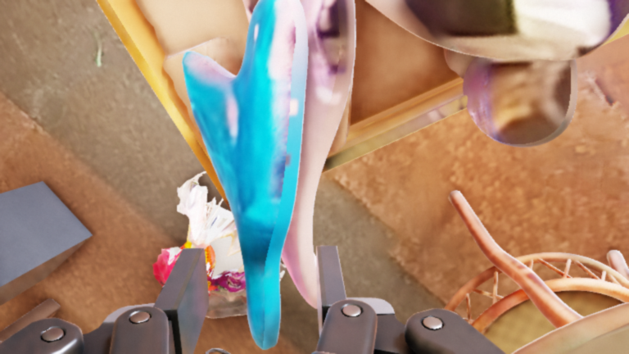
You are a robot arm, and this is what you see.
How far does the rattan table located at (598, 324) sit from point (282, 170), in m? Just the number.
0.274
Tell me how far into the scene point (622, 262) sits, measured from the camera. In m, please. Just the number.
0.800
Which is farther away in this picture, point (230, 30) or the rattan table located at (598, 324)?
rattan table located at (598, 324)
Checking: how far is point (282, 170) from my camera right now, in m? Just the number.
0.164
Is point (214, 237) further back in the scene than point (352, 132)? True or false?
True
